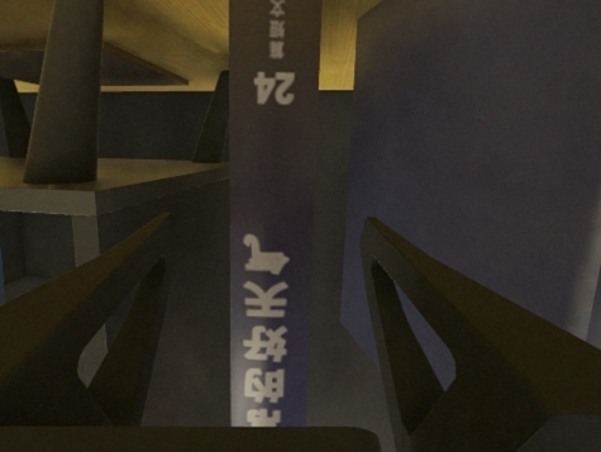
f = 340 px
[request] How far away from the viewer does the spot at (163, 196) sit in mm?
[reply] 245
[request] In this photo, does the dark book @ (280, 234) lie less than 63 millimetres from the point the shot was taken from?
[reply] Nope
[request] what's the real distance the spot at (502, 181) to the spot at (322, 274)
Measure in mm.
[reply] 524
[request] What's the camera depth reading for the spot at (151, 420) in mm?
[reply] 252
[request] What is the true 3D distance from the spot at (249, 170) to the dark book @ (280, 234) in mm?
[reply] 30
[request] How far from the camera would you say the spot at (591, 94) is in mm?
[reply] 111
[request] closer one? the spot at (322, 274) / the spot at (249, 170)
[reply] spot at (249, 170)
[request] How distant is the spot at (591, 94) from the spot at (163, 196) in mm?
[reply] 235
